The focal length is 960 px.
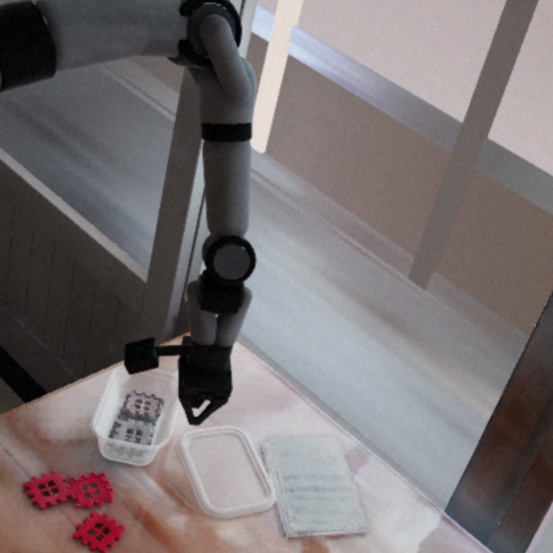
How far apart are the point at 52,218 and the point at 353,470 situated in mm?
1100

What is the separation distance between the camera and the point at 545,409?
1481mm

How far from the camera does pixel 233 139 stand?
117.3 centimetres

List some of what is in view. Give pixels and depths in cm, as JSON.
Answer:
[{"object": "clear plastic lid", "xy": [237, 482], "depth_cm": 139.6}]

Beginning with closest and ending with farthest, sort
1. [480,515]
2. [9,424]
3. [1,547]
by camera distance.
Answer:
1. [1,547]
2. [9,424]
3. [480,515]

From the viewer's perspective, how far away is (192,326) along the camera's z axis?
4.140 feet

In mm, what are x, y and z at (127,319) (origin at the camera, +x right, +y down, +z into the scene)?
(-331, 95, 2177)

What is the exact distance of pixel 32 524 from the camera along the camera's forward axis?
126.8cm

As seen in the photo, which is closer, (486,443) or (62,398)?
(62,398)

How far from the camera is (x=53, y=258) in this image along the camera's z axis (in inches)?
91.42

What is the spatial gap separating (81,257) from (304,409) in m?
0.865

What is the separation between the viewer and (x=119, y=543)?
127.2 centimetres

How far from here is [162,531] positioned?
51.20 inches

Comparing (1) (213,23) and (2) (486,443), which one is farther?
(2) (486,443)

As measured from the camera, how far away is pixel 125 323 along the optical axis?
2.189 metres

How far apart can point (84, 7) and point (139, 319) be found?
1164 millimetres

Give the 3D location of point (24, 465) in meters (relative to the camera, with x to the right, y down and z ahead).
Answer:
(-0.342, 0.256, 1.343)

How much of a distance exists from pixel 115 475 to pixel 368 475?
0.375 metres
